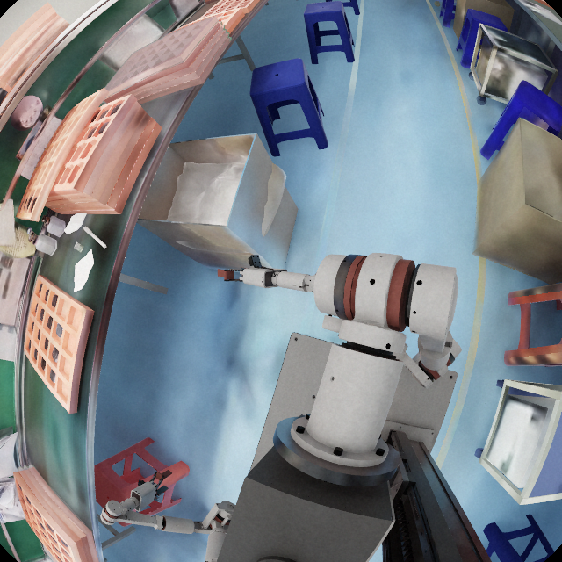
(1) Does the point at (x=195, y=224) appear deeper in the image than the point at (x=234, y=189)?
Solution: no
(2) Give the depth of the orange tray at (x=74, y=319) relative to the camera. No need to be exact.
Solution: 63 cm
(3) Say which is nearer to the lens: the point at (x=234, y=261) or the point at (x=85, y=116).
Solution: the point at (x=85, y=116)
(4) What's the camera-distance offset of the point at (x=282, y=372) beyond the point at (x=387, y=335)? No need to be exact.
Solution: 56 cm
